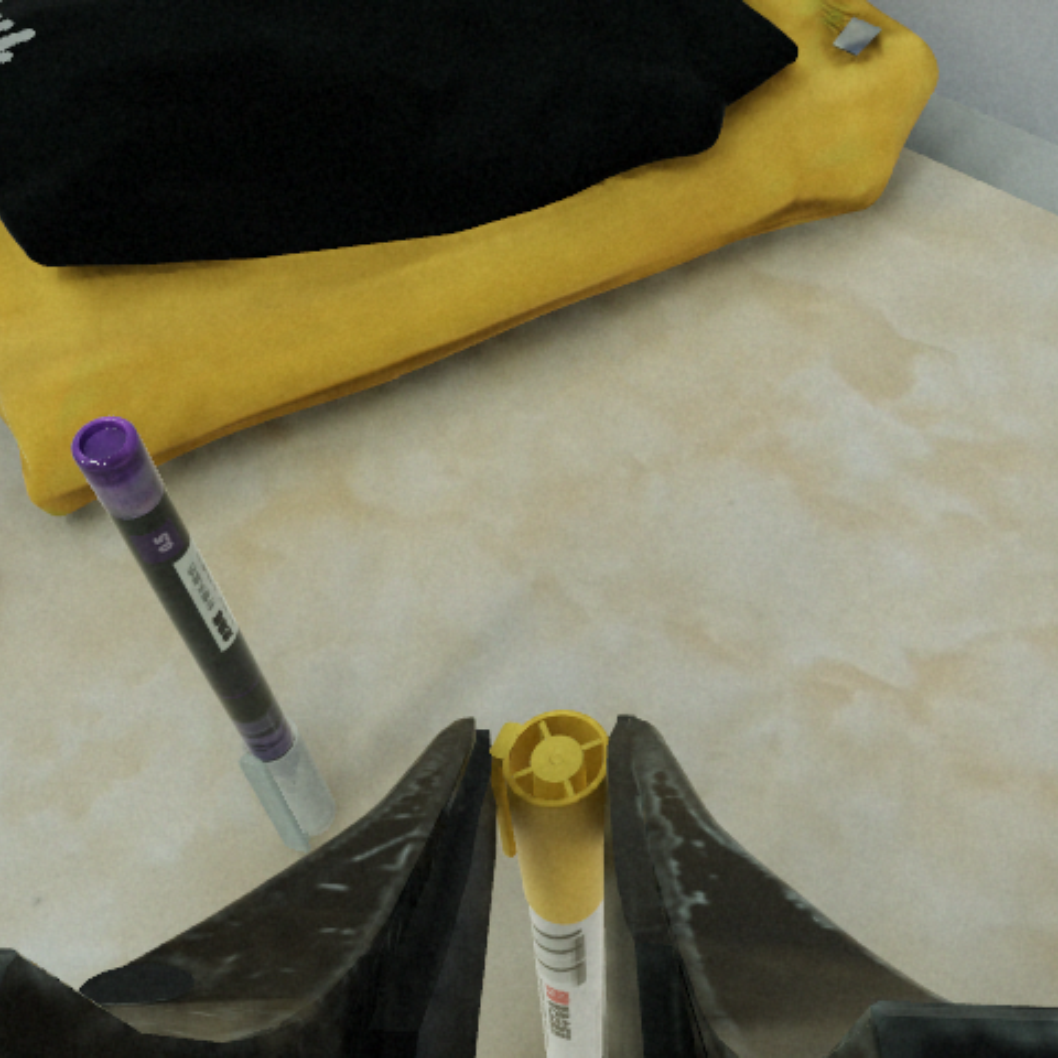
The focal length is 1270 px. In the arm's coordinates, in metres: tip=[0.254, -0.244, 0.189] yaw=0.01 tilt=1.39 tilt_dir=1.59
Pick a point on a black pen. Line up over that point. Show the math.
Black pen: at (122, 446)
Going straight down, the gripper lands at: (598, 1019)
Error right in the picture ≈ -0.065 m
Error up in the picture ≈ 0.049 m
Picture right, in the arm's axes = (cos(yaw), sin(yaw)) = (cos(0.01), sin(0.01)) = (1.000, 0.010)
Picture up, in the arm's axes = (-sin(yaw), cos(yaw)) = (-0.010, 1.000)
Move = error right * picture right + error up * picture up = -0.065 * (1.000, 0.010) + 0.049 * (-0.010, 1.000) = (-0.065, 0.048) m
Target = tip + move = (0.254, -0.244) + (-0.065, 0.048) = (0.189, -0.196) m
Distance to move = sqrt((-0.065)^2 + 0.048^2) = 0.081 m
Lined up to begin with (within 0.02 m)? 0.081 >= 0.02, so no
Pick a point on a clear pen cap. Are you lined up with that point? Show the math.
Clear pen cap: at (296, 803)
Going straight down, the gripper lands at: (598, 1019)
Error right in the picture ≈ -0.066 m
Error up in the picture ≈ 0.040 m
Picture right, in the arm's axes = (cos(yaw), sin(yaw)) = (cos(0.01), sin(0.01)) = (1.000, 0.010)
Picture up, in the arm's axes = (-sin(yaw), cos(yaw)) = (-0.010, 1.000)
Move = error right * picture right + error up * picture up = -0.066 * (1.000, 0.010) + 0.040 * (-0.010, 1.000) = (-0.066, 0.039) m
Target = tip + move = (0.254, -0.244) + (-0.066, 0.039) = (0.188, -0.205) m
Distance to move = sqrt((-0.066)^2 + 0.039^2) = 0.077 m
Lined up (within 0.02 m)? 0.077 >= 0.02, so no
